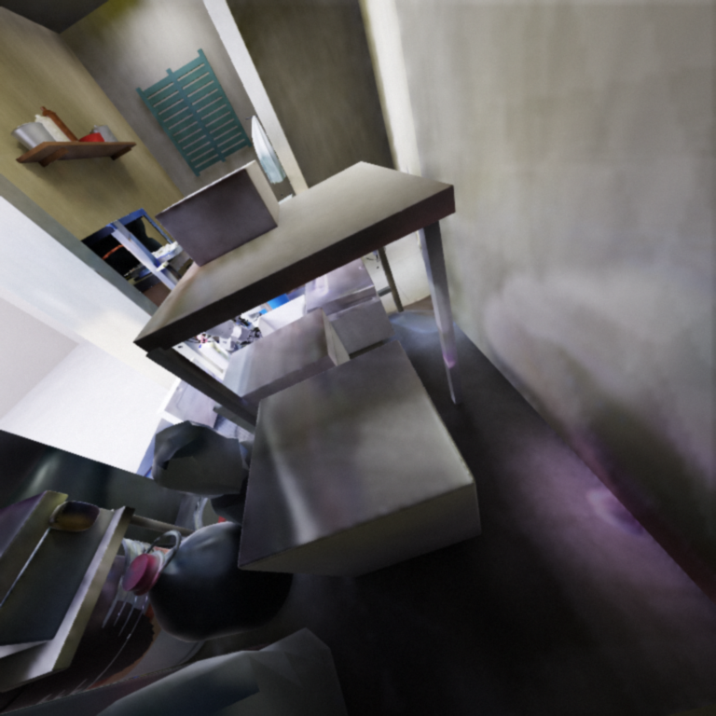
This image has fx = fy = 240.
The distance of the dark rounded container at (203, 589) from the box at (237, 199) is about 1.049 metres.
The range from the camera to the dark rounded container at (203, 589) is 0.586 metres.
In this image, the depth of the box at (237, 199) is roughly 0.717 metres.
The spot at (18, 523) has a depth from the camera of 0.493 metres.
In this photo, of the spot at (240, 179) and the spot at (0, 568), the one closer to the camera is the spot at (0, 568).
The distance of the spot at (240, 179) from the spot at (208, 228) is about 0.180 metres.
Going straight from the spot at (155, 301) to the spot at (150, 709) covers 1.903 metres.
